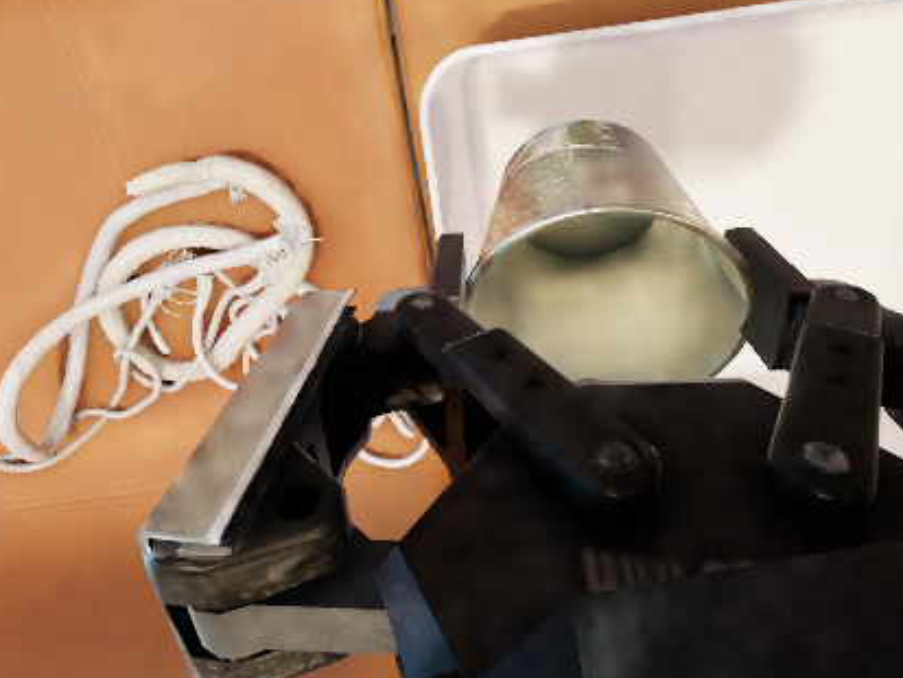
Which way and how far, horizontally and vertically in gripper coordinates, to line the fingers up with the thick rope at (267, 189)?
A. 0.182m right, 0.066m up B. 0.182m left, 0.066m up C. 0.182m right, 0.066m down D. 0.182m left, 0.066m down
D. 0.182m left, 0.066m down

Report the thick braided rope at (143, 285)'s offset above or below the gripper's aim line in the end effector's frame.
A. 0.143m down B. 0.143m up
A. 0.143m down

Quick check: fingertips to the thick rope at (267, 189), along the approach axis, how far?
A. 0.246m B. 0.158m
A. 0.246m

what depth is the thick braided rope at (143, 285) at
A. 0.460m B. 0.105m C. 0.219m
A. 0.460m

